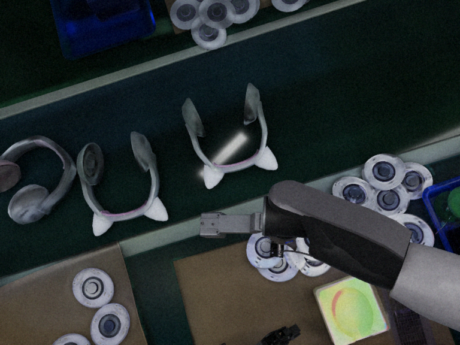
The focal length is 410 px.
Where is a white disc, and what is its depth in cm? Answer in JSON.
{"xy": [117, 318], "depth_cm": 90.9}
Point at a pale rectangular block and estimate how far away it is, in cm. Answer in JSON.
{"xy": [354, 306], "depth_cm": 86.6}
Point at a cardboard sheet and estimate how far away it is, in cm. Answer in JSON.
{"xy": [46, 294], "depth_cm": 93.6}
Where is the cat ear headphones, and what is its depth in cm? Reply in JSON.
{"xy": [191, 124], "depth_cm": 92.5}
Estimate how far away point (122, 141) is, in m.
1.005
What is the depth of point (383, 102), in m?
0.973
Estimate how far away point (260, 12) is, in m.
1.041
